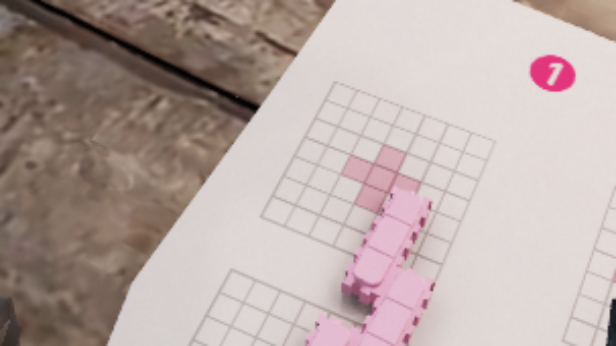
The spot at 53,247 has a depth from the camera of 16.6 cm.
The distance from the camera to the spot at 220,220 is 16.6 cm.
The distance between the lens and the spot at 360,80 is 18.3 cm.
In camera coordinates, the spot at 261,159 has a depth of 17.3 cm.
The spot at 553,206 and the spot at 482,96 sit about 2.7 cm from each other.
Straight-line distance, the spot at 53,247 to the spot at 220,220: 3.1 cm.
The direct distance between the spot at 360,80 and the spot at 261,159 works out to 2.7 cm.
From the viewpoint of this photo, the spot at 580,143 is 17.5 cm away.
